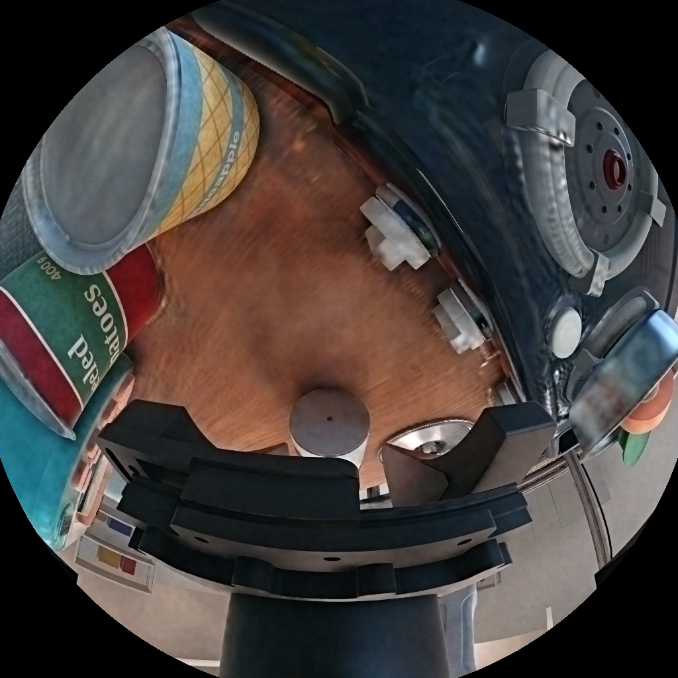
### How far off is the spot at (70,302) from whoever took this picture?
47 mm

### Give me the depth of the white stove button @ (559,343).
70 mm

### I'm trying to figure out how much farther back the spot at (575,481) is than the stove knob @ (394,251). Any idea?
158 mm

### Find the distance between the silver pan @ (588,418) and the white stove button @ (559,343).
45 mm

### Tell me the distance between the camera and the silver pan @ (588,418).
68 mm

